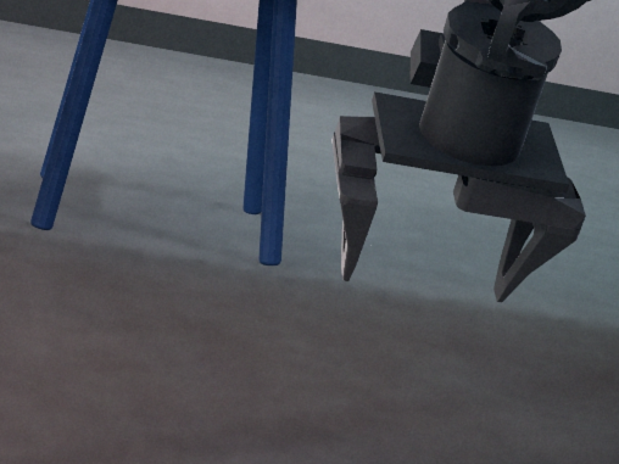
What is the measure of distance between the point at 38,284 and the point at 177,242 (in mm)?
417

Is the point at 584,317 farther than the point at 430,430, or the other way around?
the point at 584,317

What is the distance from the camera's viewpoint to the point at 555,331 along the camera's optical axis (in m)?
2.701

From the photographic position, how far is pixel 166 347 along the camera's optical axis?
7.353 feet

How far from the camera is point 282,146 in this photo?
2.730 metres

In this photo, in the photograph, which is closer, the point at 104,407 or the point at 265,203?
the point at 104,407

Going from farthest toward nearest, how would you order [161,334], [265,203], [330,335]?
1. [265,203]
2. [330,335]
3. [161,334]

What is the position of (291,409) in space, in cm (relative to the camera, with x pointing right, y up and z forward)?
(-2.1, -21.1, 209.6)

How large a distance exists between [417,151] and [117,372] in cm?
122.9

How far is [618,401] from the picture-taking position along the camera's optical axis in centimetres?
239.7

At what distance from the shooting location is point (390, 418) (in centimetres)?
213.6

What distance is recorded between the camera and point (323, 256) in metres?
2.895

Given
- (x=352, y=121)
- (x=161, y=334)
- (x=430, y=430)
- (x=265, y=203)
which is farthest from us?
(x=265, y=203)

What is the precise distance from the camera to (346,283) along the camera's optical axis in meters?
2.749

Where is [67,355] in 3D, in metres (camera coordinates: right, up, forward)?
(-0.293, -0.149, 2.136)

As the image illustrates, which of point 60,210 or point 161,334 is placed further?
point 60,210

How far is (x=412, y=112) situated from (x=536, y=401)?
1.408 m

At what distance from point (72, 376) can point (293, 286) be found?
0.660m

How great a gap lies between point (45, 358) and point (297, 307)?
53.8 centimetres

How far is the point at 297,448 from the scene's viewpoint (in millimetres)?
1967

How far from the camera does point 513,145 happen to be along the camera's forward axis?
36.90 inches

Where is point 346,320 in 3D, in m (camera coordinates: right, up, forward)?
(0.053, -0.128, 2.532)

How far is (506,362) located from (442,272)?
0.486 m
